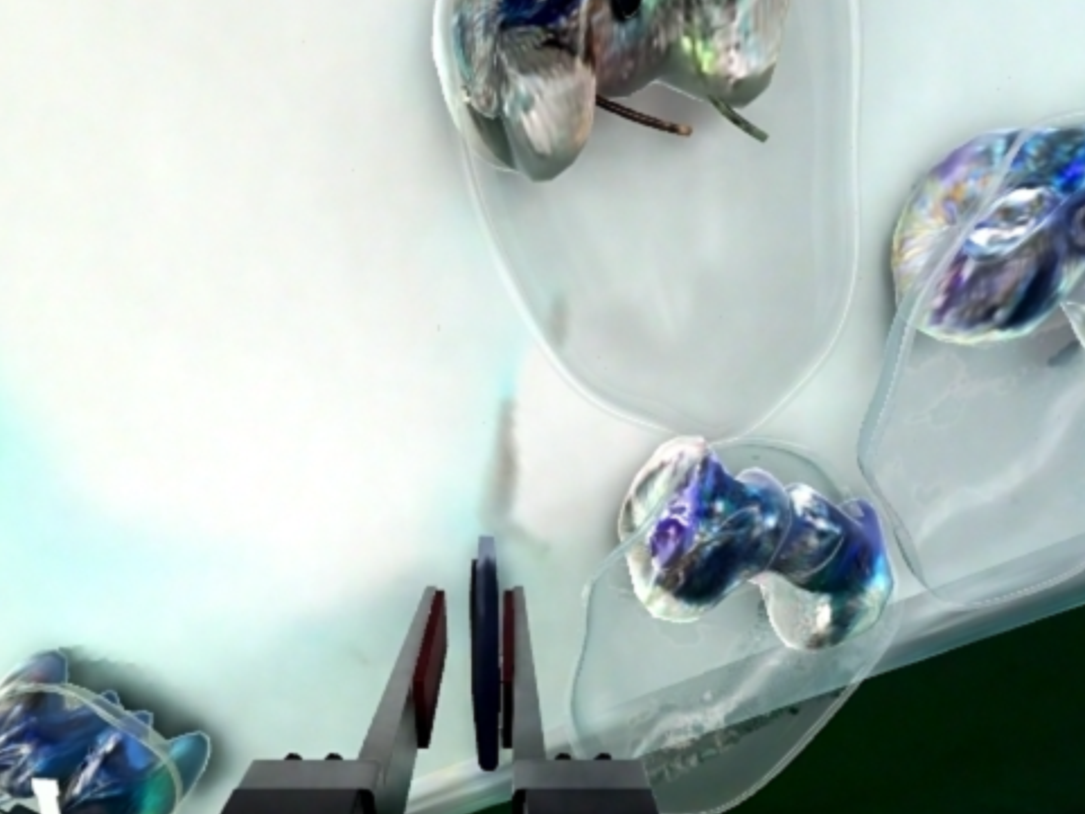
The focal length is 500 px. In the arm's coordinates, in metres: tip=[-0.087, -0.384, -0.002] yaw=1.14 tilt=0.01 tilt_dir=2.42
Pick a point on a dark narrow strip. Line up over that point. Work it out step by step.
Dark narrow strip: at (486, 691)
Going straight down, the gripper lands at: (482, 561)
Error right in the picture: about 0.001 m
Error up in the picture: about -0.067 m
Picture right, in the arm's axes = (cos(yaw), sin(yaw)) = (cos(1.14), sin(1.14)) = (0.418, 0.909)
Picture up, in the arm's axes = (-sin(yaw), cos(yaw)) = (-0.909, 0.418)
Move = error right * picture right + error up * picture up = 0.001 * (0.418, 0.909) + (-0.067) * (-0.909, 0.418) = (0.061, -0.027) m
Goal = tip + move = (-0.087, -0.384) + (0.061, -0.027) = (-0.026, -0.411) m
Length of the move = sqrt(0.061^2 + (-0.027)^2) = 0.067 m
Already lined up (within 0.02 m)? 0.067 >= 0.02, so no
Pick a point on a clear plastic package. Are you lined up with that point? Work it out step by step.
Clear plastic package: at (765, 630)
Going straight down, the gripper lands at: (482, 561)
Error right in the picture: about 0.121 m
Error up in the picture: about -0.033 m
Picture right, in the arm's axes = (cos(yaw), sin(yaw)) = (cos(1.14), sin(1.14)) = (0.418, 0.909)
Picture up, in the arm's axes = (-sin(yaw), cos(yaw)) = (-0.909, 0.418)
Move = error right * picture right + error up * picture up = 0.121 * (0.418, 0.909) + (-0.033) * (-0.909, 0.418) = (0.081, 0.096) m
Goal = tip + move = (-0.087, -0.384) + (0.081, 0.096) = (-0.006, -0.288) m
Length of the move = sqrt(0.081^2 + 0.096^2) = 0.126 m
Lined up (within 0.02 m)? 0.126 >= 0.02, so no
